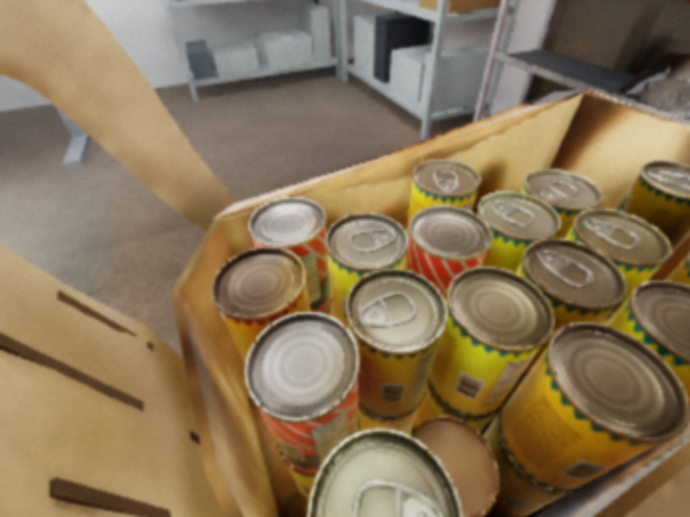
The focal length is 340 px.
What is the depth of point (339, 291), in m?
0.23
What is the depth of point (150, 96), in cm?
23.4
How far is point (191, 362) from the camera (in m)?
0.17
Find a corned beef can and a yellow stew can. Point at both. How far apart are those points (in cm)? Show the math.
Corned beef can: pixel (315, 376), depth ~ 15.5 cm
Yellow stew can: pixel (496, 352), depth ~ 16.4 cm
Difference across the image ~ 8.8 cm
Depth difference = 16.4 - 15.5 = 0.9 cm
Straight-line distance = sqrt(difference across the image**2 + depth difference**2) = sqrt(8.8**2 + 0.9**2) = 8.8 cm
